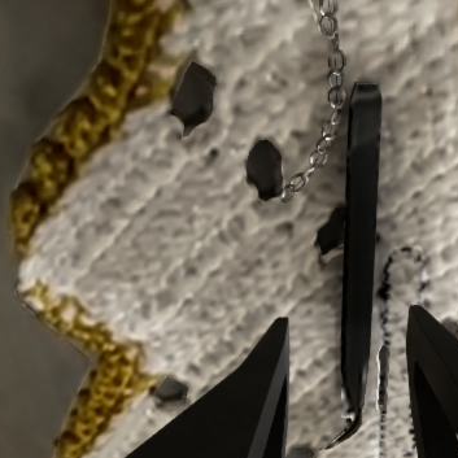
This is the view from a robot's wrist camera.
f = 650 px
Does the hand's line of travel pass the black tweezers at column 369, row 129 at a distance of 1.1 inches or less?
Nope.
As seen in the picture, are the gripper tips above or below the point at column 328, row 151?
Below.
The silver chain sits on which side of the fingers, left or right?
Left.
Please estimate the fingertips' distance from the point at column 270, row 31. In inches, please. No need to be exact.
3 inches.
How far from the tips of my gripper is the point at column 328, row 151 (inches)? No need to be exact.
2 inches.
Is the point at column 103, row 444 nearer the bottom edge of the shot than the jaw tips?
Yep.
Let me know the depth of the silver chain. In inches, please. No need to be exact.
7 inches.
